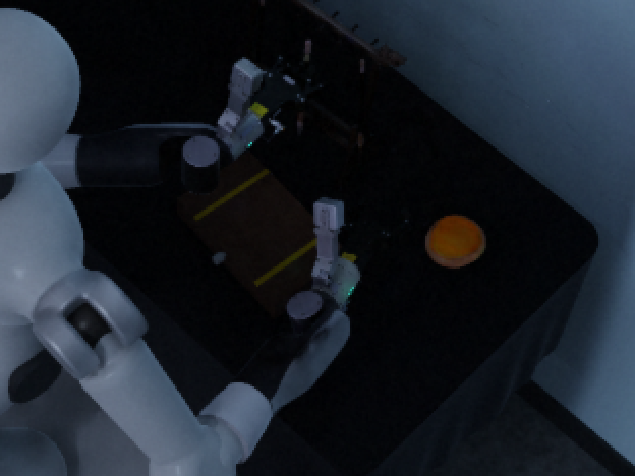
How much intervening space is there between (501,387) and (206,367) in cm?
54.4

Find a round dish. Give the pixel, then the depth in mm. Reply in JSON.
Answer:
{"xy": [460, 251], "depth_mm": 2616}

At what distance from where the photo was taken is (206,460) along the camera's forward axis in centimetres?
212.9

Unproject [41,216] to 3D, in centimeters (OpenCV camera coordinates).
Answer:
(-36.3, -2.8, 200.7)

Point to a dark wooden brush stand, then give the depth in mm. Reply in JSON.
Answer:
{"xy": [334, 123], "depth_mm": 2620}

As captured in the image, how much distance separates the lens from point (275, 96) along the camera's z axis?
8.007 ft

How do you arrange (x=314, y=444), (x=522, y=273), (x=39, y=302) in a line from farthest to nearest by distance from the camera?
(x=522, y=273)
(x=314, y=444)
(x=39, y=302)

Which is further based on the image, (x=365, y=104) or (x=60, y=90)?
(x=365, y=104)

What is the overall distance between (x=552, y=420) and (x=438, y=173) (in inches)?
31.87

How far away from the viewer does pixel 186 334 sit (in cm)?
252.1

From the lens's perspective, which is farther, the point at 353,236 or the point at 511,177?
the point at 511,177

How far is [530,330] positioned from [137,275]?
0.680 metres

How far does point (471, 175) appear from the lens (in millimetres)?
2705

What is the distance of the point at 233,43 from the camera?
282.3 centimetres

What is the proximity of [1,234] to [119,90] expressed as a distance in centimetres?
81.1

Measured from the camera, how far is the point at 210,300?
254.4 cm

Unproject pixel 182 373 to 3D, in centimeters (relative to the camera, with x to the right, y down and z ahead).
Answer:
(-23.6, 23.6, 266.5)

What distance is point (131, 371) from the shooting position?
201.0cm

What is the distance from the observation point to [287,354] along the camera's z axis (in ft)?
7.467
